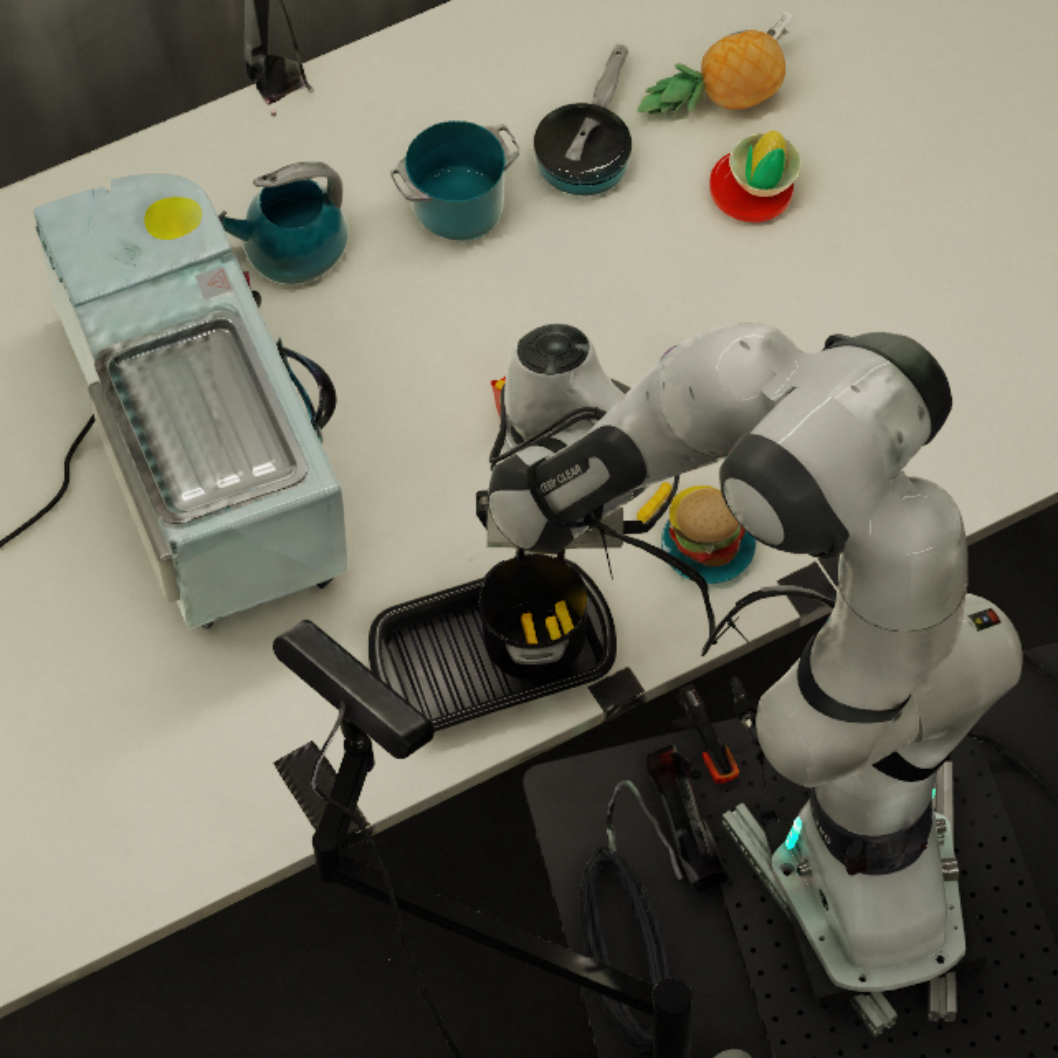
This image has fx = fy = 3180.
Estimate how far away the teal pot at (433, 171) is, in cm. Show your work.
Actual span ≈ 13.2 cm
Opposite edges: (434, 232), (467, 120)
Span in the image = √((467 − 434)² + (232 − 120)²) = 117 px
Distance from the camera = focal length × actual span / span in the image = 3180 × 13.2 / 117 = 358.8 cm
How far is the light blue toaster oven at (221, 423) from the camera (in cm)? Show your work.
Actual span ≈ 48.5 cm
Opposite edges: (131, 175), (284, 596)
Span in the image = √((284 − 131)² + (596 − 175)²) = 448 px
Distance from the camera = focal length × actual span / span in the image = 3180 × 48.5 / 448 = 344.3 cm
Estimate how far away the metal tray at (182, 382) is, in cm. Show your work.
Actual span ≈ 15.9 cm
Opposite edges: (129, 446), (270, 386)
Span in the image = √((270 − 129)² + (446 − 386)²) = 153 px
Distance from the camera = focal length × actual span / span in the image = 3180 × 15.9 / 153 = 330.5 cm
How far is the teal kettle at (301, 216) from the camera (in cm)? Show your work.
Actual span ≈ 13.8 cm
Opposite edges: (247, 259), (343, 185)
Span in the image = √((343 − 247)² + (259 − 185)²) = 121 px
Distance from the camera = focal length × actual span / span in the image = 3180 × 13.8 / 121 = 362.7 cm
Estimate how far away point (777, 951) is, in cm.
315.4
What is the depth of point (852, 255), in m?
3.596
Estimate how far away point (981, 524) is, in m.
3.419
